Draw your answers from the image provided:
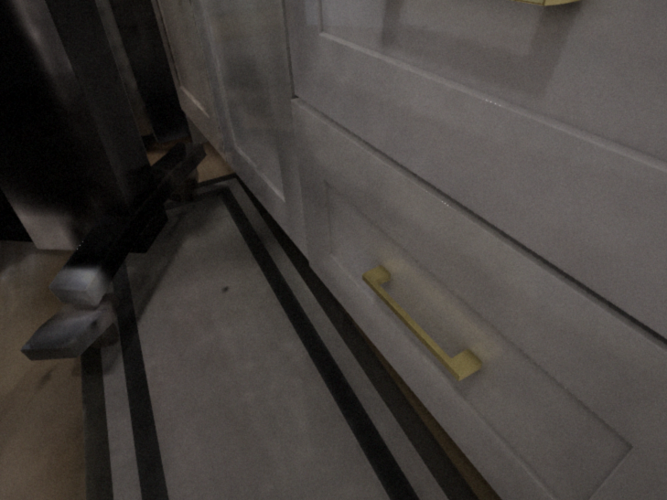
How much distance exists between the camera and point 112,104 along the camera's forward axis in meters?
0.691

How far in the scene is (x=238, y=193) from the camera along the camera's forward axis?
1092mm

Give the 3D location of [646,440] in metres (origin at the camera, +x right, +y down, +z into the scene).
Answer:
(0.177, 0.107, 0.242)

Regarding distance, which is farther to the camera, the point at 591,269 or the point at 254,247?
the point at 254,247

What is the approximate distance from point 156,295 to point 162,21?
0.705 metres

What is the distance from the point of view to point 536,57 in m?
0.226

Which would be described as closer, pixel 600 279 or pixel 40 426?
pixel 600 279

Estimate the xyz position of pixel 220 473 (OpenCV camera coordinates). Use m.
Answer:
(-0.148, 0.292, 0.556)

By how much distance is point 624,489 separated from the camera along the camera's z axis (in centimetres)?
27.0

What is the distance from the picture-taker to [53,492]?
0.556 metres

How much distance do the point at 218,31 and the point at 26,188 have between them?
433mm

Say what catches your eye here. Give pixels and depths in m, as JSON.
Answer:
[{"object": "door", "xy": [187, 50], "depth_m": 0.943}]

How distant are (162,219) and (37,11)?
0.408 meters

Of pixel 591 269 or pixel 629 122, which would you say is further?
pixel 591 269

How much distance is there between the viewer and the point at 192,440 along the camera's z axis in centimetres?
59.2

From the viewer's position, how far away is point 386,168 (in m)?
0.379

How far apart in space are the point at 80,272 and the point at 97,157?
0.189 m

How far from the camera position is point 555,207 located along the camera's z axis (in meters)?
0.243
